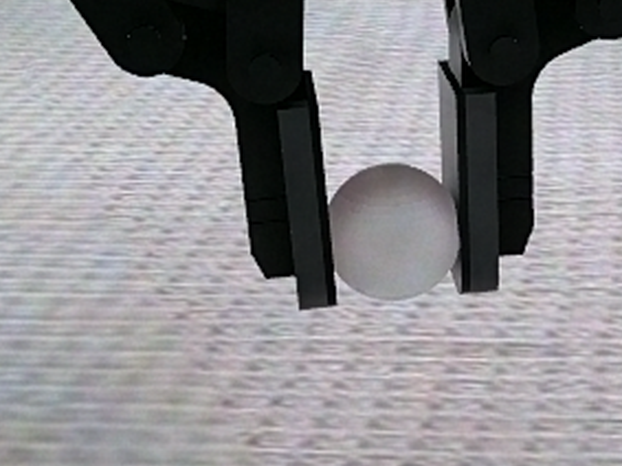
- distance to the spot at pixel (585, 159) minus distance to the ball at pixel (372, 251): 20.1 cm.
- the spot at pixel (429, 218) depth value: 23.9 cm.
- camera-to-spot at pixel (616, 135) distance: 46.1 cm.
- Euclidean the ball at pixel (372, 251)–the spot at pixel (616, 135): 24.2 cm.
- real distance the spot at pixel (585, 159) to the spot at pixel (420, 227): 21.3 cm.
- depth to the spot at pixel (240, 69): 22.9 cm.
